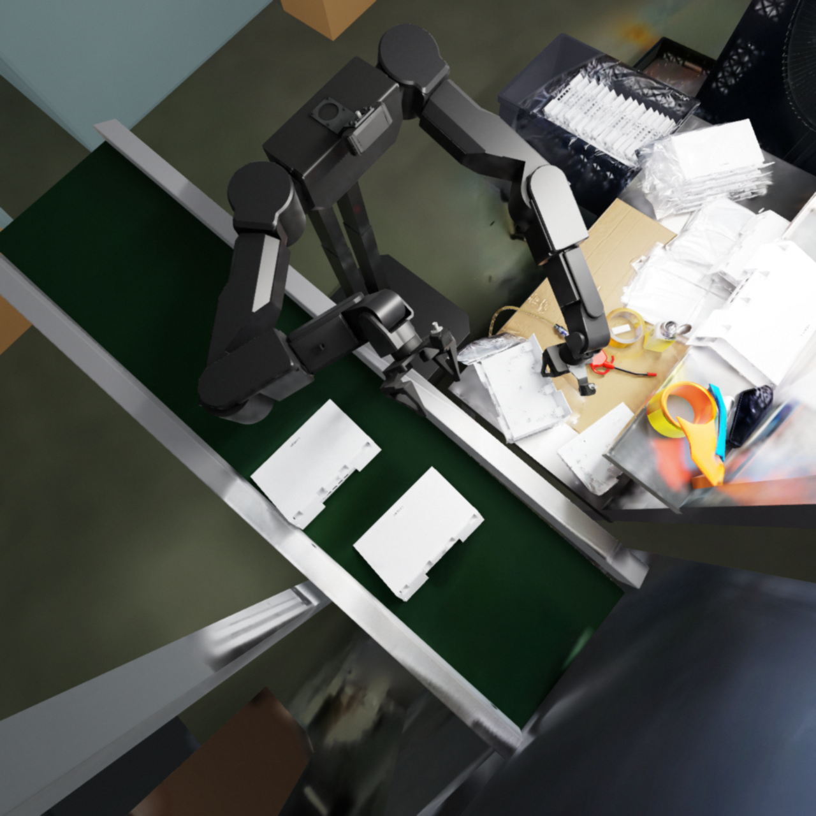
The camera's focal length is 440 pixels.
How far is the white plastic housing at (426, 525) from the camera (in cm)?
86.9
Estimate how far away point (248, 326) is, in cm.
77.8
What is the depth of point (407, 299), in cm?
198.4
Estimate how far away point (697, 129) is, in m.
1.269
